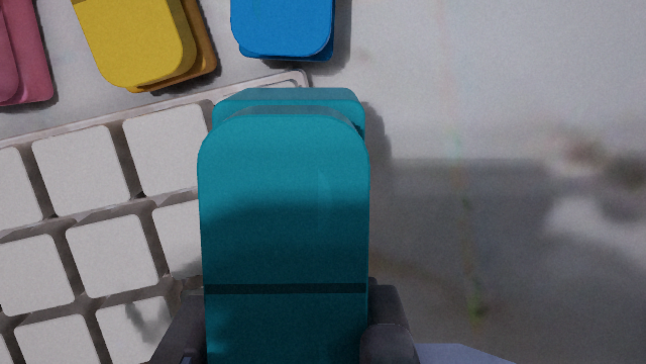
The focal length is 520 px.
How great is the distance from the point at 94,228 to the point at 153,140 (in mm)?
39

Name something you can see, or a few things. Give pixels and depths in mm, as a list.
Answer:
- long teal building block (304, 210): 88 mm

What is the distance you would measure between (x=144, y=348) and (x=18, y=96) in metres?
0.10

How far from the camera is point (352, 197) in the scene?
0.09 metres

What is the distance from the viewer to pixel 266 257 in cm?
9.0

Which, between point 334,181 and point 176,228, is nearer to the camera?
point 334,181

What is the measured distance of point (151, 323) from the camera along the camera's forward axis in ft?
0.62

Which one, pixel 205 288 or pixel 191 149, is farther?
pixel 191 149

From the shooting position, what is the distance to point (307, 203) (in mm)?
88

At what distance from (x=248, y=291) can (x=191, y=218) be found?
0.312ft

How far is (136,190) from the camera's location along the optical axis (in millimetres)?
184

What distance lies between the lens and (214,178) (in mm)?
87

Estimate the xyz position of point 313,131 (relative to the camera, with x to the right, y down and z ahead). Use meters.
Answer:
(-0.002, -0.008, 0.085)

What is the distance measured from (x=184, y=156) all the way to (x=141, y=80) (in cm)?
2.8

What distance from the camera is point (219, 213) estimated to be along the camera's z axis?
8.8cm

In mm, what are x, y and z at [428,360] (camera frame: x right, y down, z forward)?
(17, 30, 86)

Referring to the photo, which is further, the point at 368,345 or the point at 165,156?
the point at 165,156

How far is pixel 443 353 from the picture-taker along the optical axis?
88mm
